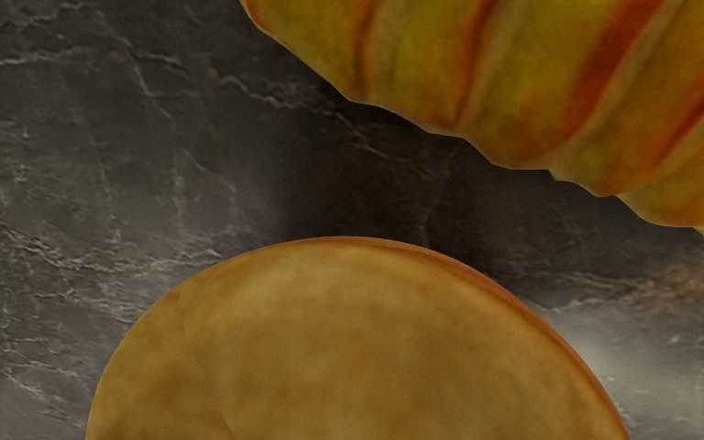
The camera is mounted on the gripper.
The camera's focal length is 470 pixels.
Q1. How far into the scene is point (471,70), counting from the camera (inches)?
A1. Approx. 2.8 inches.

Q2. How far into the scene is point (258,412), counting from the camera (inches)?
A2. Approx. 2.7 inches.

Q3. Find the depth of point (259,108). Answer in inches.
A3. Approx. 4.7 inches.

Q4. how far point (471,70) from point (362,229)
Answer in inches.
A4. Approx. 2.4 inches.

Q5. I need to know: is point (362,229) over 3 inches from the camera? Answer yes or no.
A5. Yes.

Q6. how far away is point (101,84) from the camera in this shot
Answer in inches.
A6. Approx. 5.0 inches.

Q7. Distance, point (259,108) to point (687,335) (inches)?
A7. Approx. 4.7 inches.

Q8. Point (81,109) is how far from the camera (inches)?
A8. Approx. 5.2 inches.

